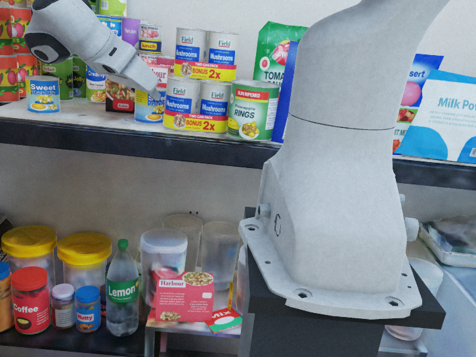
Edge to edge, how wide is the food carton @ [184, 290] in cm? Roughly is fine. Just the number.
16
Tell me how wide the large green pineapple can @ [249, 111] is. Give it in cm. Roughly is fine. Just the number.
10
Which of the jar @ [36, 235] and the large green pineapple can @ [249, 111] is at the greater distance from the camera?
jar
